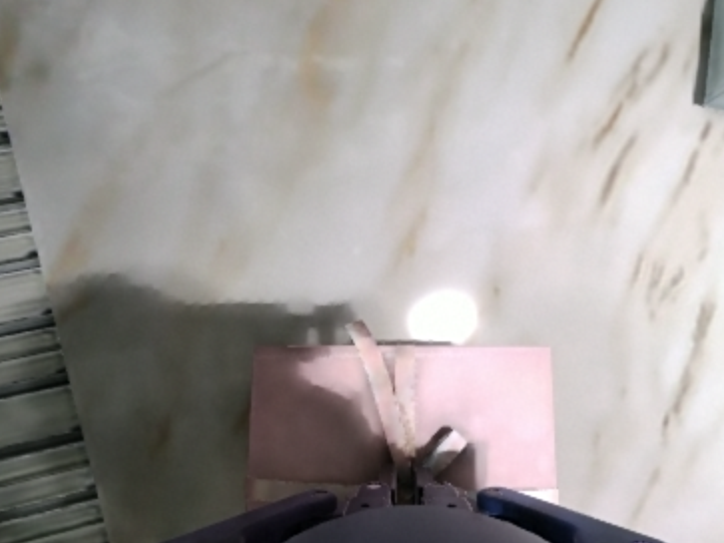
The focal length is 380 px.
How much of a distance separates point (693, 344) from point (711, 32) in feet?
0.894

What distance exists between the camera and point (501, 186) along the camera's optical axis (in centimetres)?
31.1

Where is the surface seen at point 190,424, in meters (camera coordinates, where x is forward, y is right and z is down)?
(0.286, -0.126, 0.121)

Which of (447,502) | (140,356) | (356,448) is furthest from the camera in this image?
(140,356)

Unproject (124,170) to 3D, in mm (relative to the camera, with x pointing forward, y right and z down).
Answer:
(317, -171, -67)

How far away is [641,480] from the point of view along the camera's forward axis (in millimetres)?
270

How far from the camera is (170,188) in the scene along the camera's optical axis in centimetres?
31.4

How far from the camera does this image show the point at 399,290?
0.981 feet

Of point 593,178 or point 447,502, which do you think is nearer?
point 447,502

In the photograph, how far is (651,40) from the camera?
32.8cm

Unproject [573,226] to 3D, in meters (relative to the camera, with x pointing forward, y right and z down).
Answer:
(0.305, 0.181, -0.033)

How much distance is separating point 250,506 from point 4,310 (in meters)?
0.260

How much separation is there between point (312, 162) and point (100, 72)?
6.54 inches

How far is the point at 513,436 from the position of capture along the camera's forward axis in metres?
0.164

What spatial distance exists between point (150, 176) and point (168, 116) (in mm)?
48

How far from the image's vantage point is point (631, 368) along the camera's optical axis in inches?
11.22

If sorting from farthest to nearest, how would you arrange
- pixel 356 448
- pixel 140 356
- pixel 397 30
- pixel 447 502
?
pixel 397 30 > pixel 140 356 > pixel 356 448 > pixel 447 502

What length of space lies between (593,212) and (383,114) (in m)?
0.191

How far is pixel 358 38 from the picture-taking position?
0.331 metres

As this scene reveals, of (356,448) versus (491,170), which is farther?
(491,170)

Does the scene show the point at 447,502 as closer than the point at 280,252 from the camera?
Yes

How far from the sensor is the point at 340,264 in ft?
0.994

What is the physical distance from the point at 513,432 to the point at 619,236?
0.228 metres
